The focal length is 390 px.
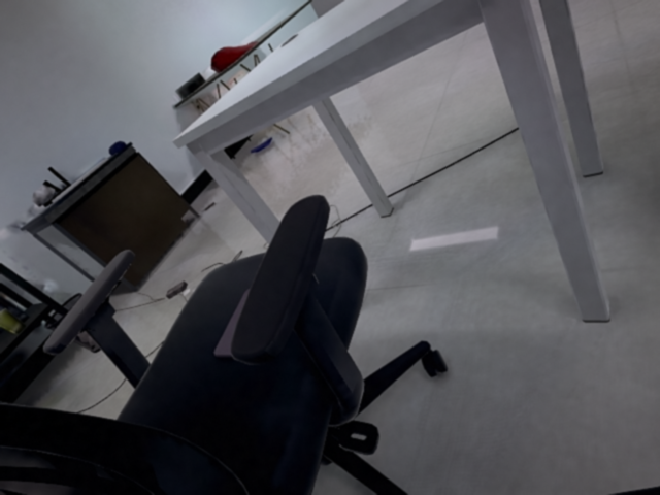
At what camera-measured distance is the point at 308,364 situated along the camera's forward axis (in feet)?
1.846

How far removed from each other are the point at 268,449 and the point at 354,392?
13.1 cm

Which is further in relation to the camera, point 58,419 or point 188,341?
point 188,341

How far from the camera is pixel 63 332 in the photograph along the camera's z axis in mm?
731

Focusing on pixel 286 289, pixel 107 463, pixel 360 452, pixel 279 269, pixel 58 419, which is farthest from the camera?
pixel 360 452

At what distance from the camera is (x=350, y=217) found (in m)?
1.741

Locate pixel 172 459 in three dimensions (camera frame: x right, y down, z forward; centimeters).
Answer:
(-16.0, 21.5, 39.2)

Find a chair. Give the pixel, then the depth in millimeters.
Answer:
(301, 386), 543 millimeters

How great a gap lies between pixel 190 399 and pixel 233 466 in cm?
18.8

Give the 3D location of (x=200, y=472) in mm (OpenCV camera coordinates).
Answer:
(-135, 235, 404)

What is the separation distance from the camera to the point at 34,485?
14.05 inches

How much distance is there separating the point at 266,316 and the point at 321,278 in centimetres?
24.4

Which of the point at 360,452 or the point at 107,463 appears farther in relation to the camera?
the point at 360,452

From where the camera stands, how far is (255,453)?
1.658 feet

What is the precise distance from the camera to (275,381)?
0.572 m

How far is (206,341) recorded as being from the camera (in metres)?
0.751

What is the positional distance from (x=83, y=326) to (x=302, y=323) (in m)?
0.518

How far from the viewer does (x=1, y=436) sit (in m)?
0.291
